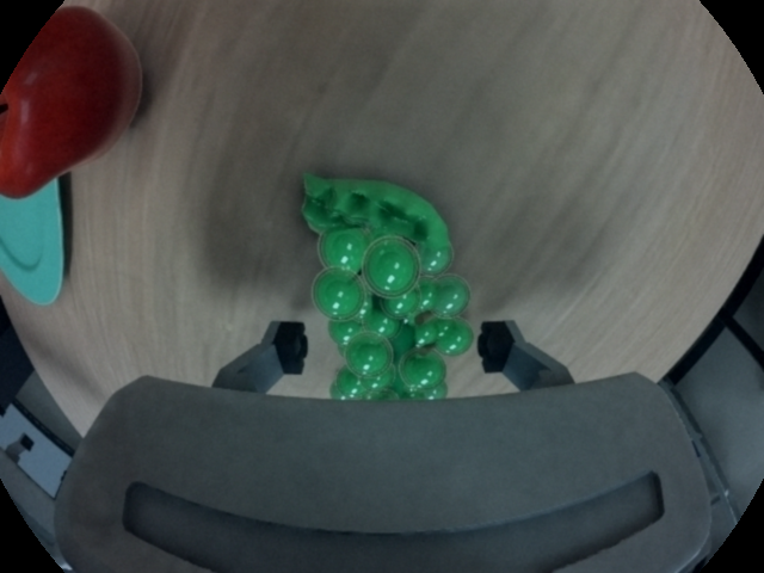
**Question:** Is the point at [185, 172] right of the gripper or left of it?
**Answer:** left

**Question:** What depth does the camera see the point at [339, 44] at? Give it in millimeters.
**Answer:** 79

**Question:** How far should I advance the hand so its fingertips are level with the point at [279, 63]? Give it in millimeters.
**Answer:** 14

